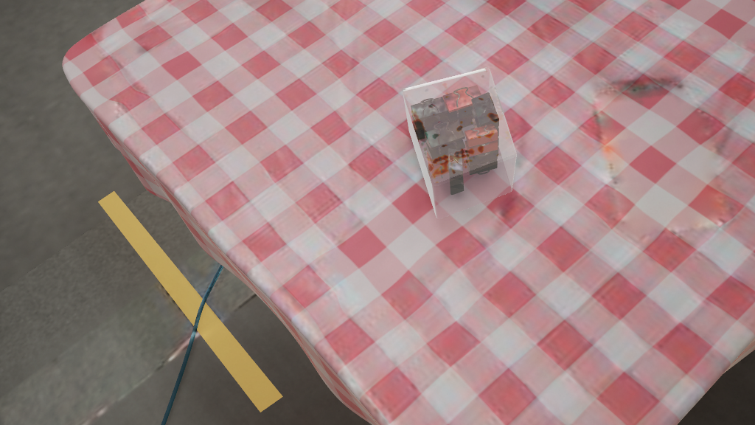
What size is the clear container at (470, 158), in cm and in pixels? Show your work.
True span ≈ 11.8 cm
Edge pixels: (443, 79), (481, 202)
Span in the image = √((481 - 443)² + (202 - 79)²) = 129 px
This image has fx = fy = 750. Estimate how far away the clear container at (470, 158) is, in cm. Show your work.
Distance = focal length · true span / span in the image = 750 · 11.8 / 129 = 68.6 cm
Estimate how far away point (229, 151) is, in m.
0.742
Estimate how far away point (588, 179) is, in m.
0.671
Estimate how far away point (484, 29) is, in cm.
79.5
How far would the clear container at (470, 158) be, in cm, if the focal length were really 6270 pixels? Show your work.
Distance = focal length · true span / span in the image = 6270 · 11.8 / 129 = 573.5 cm
